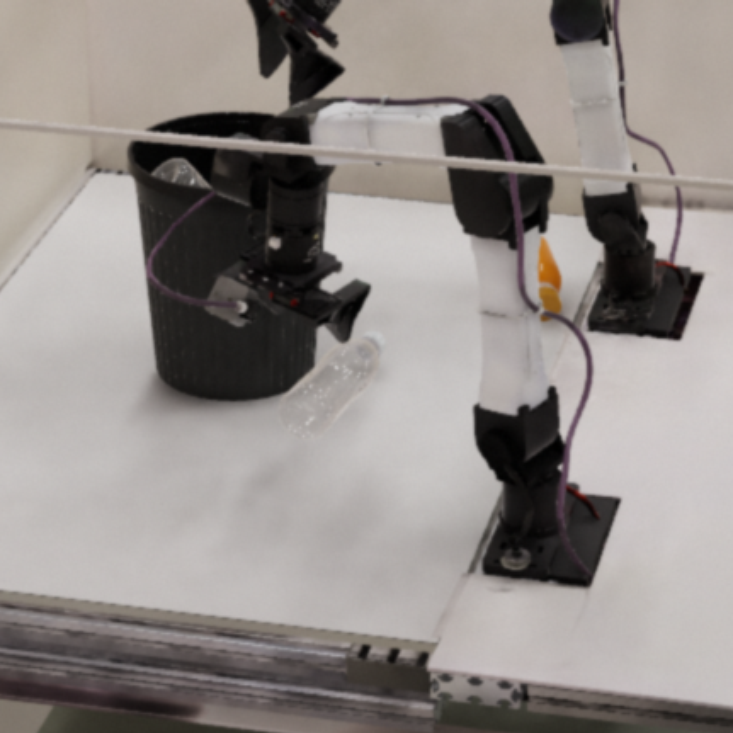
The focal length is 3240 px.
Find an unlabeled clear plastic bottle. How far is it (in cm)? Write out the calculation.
Location: (342, 368)
Edge pixels: (313, 367), (350, 403)
Span in the image = √((350 - 313)² + (403 - 367)²) = 52 px
True span ≈ 5.8 cm
Distance = focal length × true span / span in the image = 3240 × 5.8 / 52 = 361.4 cm
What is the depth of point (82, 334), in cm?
386.8
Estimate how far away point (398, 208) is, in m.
4.204
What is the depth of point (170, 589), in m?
3.323
